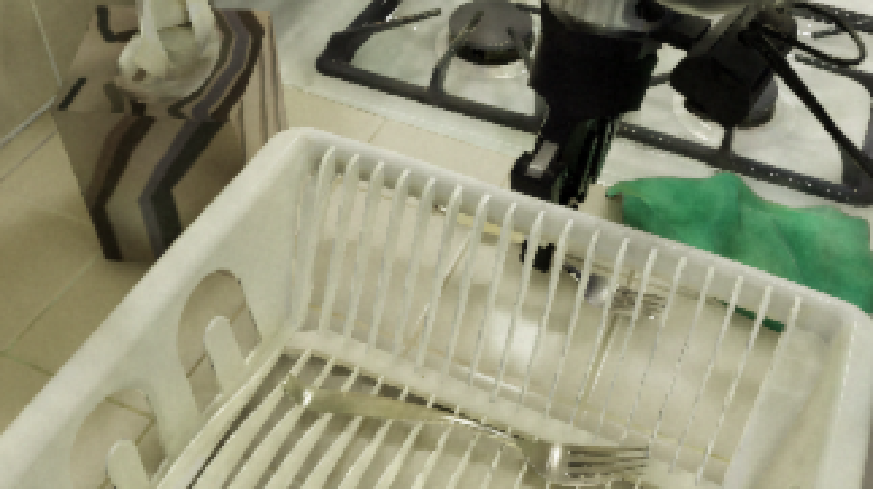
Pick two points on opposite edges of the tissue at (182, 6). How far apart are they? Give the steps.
Physical size: about 4.2 cm
Opposite edges: (135, 6), (210, 7)
Apparent size = sqrt((210 - 135)^2 + (7 - 6)^2) = 75 px
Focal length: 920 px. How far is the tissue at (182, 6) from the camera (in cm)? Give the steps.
Distance from the camera = focal length * physical size / apparent size = 920 * 4.2 / 75 = 51.5 cm
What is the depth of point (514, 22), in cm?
84.1
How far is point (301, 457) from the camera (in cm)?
49.8
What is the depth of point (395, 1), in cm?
86.4
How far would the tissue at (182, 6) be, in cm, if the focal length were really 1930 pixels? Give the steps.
Distance from the camera = focal length * physical size / apparent size = 1930 * 4.2 / 75 = 108.1 cm
